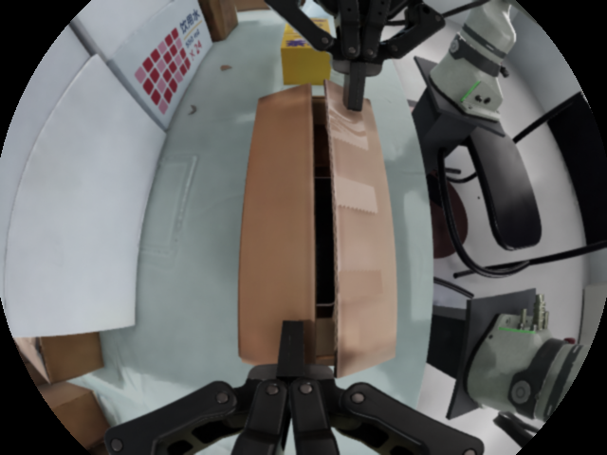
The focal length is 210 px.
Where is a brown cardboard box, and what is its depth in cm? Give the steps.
Location: (347, 149)
Edges: (240, 228), (393, 228)
Size in the image = 393 − 240 = 153 px
Actual size ≈ 10.5 cm
Depth = focal length × actual size / size in the image = 210 × 10.5 / 153 = 14.4 cm
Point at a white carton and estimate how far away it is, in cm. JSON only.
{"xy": [103, 154], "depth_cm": 18.6}
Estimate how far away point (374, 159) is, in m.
0.15
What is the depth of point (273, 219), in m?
0.14
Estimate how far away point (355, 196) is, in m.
0.13
